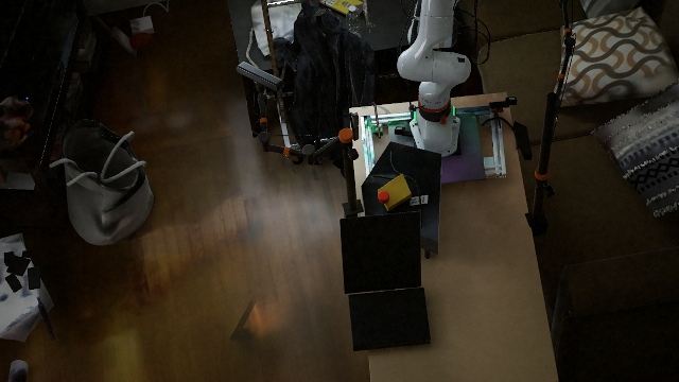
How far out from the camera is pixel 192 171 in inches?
223.51

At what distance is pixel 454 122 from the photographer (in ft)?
15.512

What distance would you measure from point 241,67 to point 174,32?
192.0cm

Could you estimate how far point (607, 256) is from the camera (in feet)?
15.767

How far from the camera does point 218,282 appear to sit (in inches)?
211.00

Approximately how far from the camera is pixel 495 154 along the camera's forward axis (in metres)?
4.716

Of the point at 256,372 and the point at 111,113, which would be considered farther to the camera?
the point at 111,113

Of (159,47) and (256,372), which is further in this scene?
(159,47)

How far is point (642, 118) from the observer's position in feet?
16.063

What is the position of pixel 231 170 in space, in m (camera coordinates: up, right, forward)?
(0.091, -0.474, 5.668)

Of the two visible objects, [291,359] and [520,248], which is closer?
[520,248]

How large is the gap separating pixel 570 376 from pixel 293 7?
1.920 meters

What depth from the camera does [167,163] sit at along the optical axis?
570.7 centimetres

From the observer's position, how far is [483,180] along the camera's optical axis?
4.687 metres

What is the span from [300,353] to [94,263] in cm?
98.9

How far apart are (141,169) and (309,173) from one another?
0.778m

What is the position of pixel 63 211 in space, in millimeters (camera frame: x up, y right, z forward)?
(-89, -1193, 5555)
